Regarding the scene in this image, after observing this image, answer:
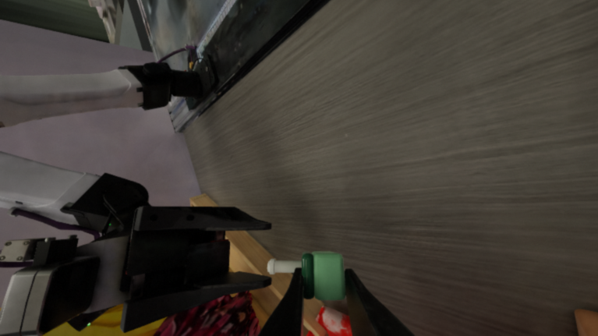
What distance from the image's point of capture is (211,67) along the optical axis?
17.53 inches

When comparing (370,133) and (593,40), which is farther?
(370,133)

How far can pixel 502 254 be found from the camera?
19.1 centimetres

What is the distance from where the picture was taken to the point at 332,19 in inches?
9.84

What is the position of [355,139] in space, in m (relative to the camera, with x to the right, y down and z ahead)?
(0.081, -0.040, 0.266)

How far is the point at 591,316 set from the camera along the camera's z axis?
6.19 inches

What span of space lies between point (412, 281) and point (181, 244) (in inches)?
11.68

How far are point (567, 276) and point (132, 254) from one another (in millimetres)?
389

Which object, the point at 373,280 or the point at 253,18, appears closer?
the point at 373,280

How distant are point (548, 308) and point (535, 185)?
12.2cm

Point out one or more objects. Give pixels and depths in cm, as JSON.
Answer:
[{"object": "green block", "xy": [327, 277], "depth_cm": 12.5}]

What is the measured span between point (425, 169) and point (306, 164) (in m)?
0.177

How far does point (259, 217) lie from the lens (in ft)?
1.574

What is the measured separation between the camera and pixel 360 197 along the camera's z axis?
28.1 centimetres

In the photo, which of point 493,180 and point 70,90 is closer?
point 493,180

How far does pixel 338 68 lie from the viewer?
25.9 centimetres

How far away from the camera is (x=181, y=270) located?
213mm

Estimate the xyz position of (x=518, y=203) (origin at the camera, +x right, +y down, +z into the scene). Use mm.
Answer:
(206, 33, 176)
